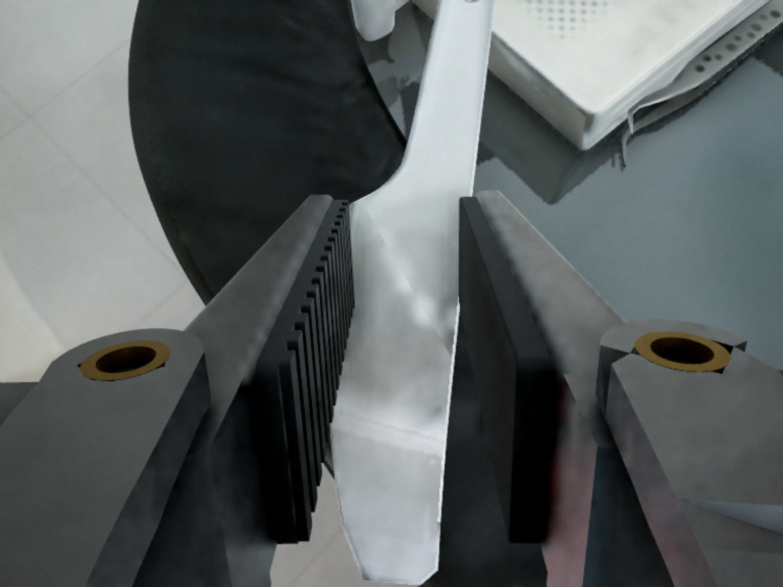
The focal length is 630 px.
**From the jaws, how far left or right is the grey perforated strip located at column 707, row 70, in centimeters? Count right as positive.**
10.6

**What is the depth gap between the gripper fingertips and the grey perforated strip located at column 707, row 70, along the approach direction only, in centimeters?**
12.8

